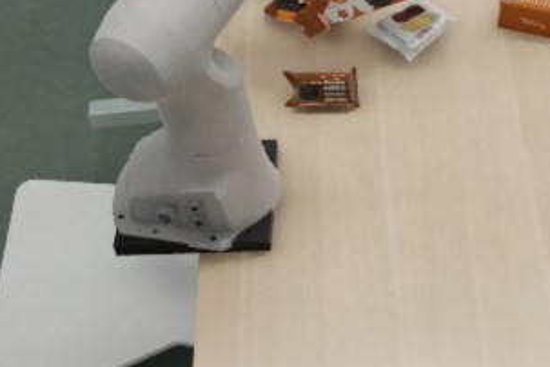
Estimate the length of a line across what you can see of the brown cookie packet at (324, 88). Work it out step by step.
Actual span: about 8.8 cm
Endpoints: (294, 90), (357, 87)
Span in the image = sqrt((357 - 294)^2 + (90 - 87)^2) = 63 px
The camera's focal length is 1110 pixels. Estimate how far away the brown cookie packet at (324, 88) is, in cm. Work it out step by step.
Distance from the camera = focal length * actual span / span in the image = 1110 * 8.8 / 63 = 155.0 cm
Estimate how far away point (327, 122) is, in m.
1.561
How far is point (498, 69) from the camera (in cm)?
159.0
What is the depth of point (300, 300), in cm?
136.3
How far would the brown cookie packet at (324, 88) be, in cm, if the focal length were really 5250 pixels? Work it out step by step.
Distance from the camera = focal length * actual span / span in the image = 5250 * 8.8 / 63 = 733.3 cm
